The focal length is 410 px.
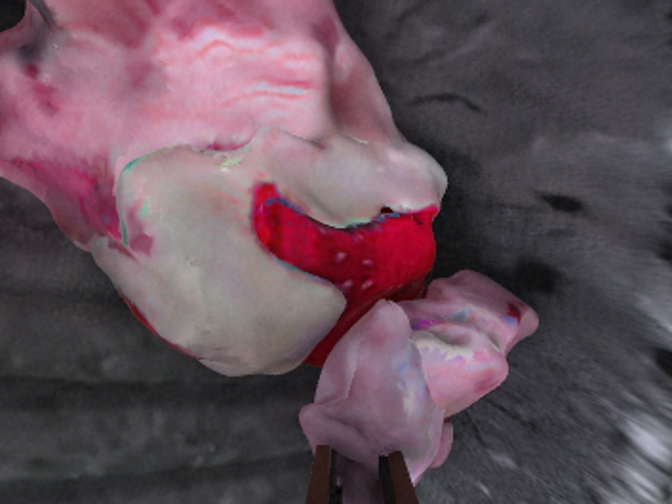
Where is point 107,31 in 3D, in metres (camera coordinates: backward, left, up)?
(-0.127, 0.071, 0.069)

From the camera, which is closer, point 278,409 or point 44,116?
point 44,116

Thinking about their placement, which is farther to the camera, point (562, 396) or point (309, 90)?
point (562, 396)

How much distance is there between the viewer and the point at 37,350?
138mm

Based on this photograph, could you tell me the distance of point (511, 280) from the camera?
0.181m

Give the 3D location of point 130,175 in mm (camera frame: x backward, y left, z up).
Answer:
(-127, 64, 24)

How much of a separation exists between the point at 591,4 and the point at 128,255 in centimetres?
15.9

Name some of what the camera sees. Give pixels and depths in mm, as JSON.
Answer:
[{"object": "light pink garment", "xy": [389, 360], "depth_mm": 133}, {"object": "white garment", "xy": [229, 303], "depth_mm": 121}]

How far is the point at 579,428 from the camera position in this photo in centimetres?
16.9

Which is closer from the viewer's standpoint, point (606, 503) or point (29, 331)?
point (29, 331)

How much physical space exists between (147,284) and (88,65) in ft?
0.239

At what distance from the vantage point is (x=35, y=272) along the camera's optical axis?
14.5 cm

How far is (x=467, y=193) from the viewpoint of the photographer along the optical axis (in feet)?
0.583

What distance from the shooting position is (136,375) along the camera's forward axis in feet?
0.500

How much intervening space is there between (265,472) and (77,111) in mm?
157

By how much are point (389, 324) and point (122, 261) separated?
0.094 meters

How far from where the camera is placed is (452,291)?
16.9 cm

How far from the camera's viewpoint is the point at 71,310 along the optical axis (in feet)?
0.489
